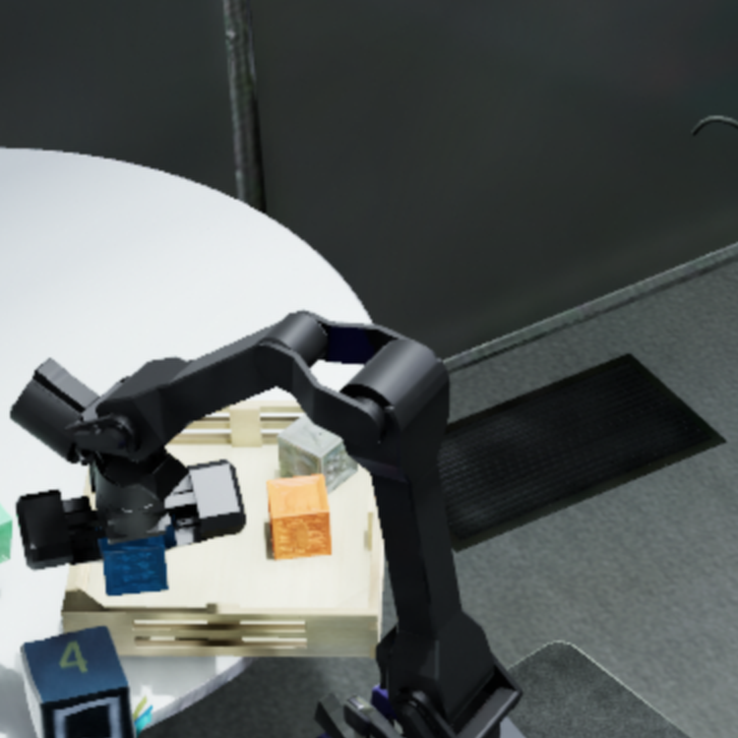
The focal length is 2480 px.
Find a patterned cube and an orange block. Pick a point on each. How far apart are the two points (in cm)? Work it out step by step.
Patterned cube: pixel (59, 698), depth ≈ 208.8 cm
Orange block: pixel (305, 505), depth ≈ 228.5 cm
Offset across the image ≈ 27.3 cm
Depth offset = 228.5 - 208.8 = 19.7 cm
Total distance = √(offset across the image² + depth offset²) = √(27.3² + 19.7²) = 33.7 cm
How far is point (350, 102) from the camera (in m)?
3.304
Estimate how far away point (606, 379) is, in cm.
366.0
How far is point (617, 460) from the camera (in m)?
3.523
